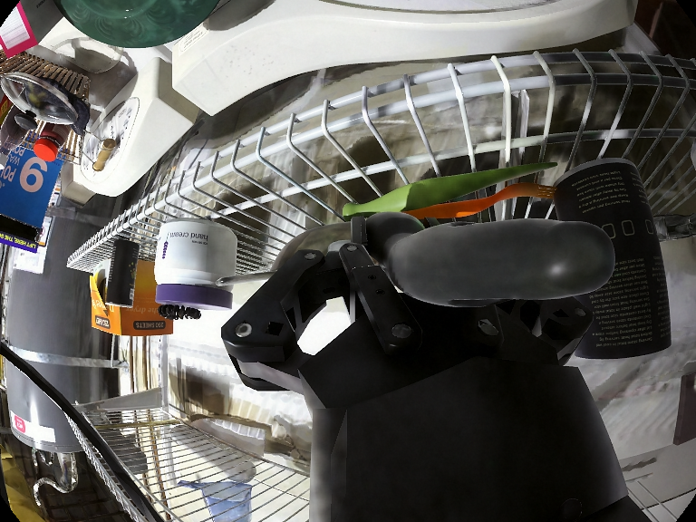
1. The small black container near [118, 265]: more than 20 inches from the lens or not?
No
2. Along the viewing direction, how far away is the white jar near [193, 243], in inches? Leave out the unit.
10.0
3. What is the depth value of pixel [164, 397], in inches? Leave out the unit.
25.8
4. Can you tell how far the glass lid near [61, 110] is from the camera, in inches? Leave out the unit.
9.8
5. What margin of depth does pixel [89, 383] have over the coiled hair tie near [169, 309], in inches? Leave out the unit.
17.8
